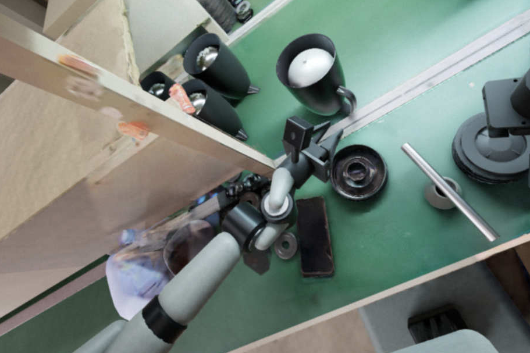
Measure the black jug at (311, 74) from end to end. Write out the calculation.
Physical size ≈ 19.1 cm
Edges: (296, 38), (328, 115)
Size in the image = √((328 - 296)² + (115 - 38)²) = 83 px
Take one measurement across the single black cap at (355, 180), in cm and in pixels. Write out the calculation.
Physical size ≈ 12.9 cm
Edges: (348, 200), (369, 146)
Size in the image = √((369 - 348)² + (200 - 146)²) = 58 px
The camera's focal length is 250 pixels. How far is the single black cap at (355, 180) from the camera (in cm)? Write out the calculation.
Distance = focal length × physical size / size in the image = 250 × 12.9 / 58 = 55.6 cm
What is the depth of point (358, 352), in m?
1.025
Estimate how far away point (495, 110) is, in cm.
30.4
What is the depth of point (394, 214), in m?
0.512
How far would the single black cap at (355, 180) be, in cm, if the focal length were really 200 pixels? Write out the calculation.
Distance = focal length × physical size / size in the image = 200 × 12.9 / 58 = 44.5 cm
